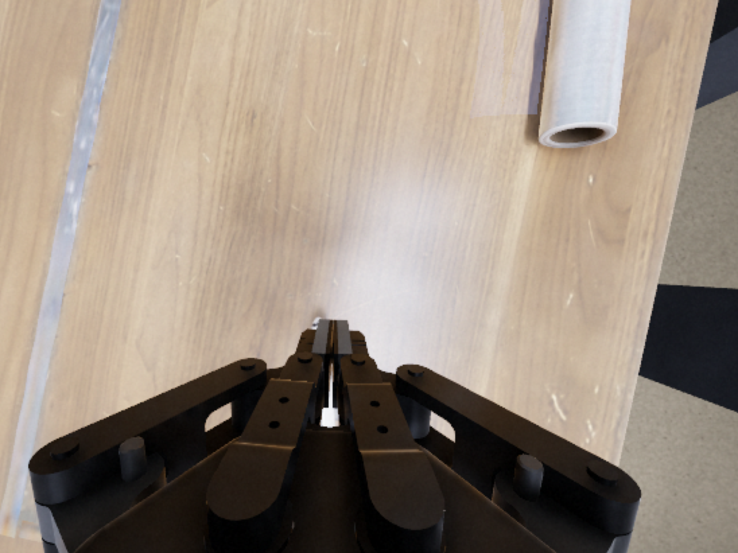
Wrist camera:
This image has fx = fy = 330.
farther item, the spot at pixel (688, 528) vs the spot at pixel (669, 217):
The spot at pixel (688, 528)
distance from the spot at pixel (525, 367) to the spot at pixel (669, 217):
6.2 inches
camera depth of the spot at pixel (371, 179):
10.3 inches
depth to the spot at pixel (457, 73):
10.4 inches
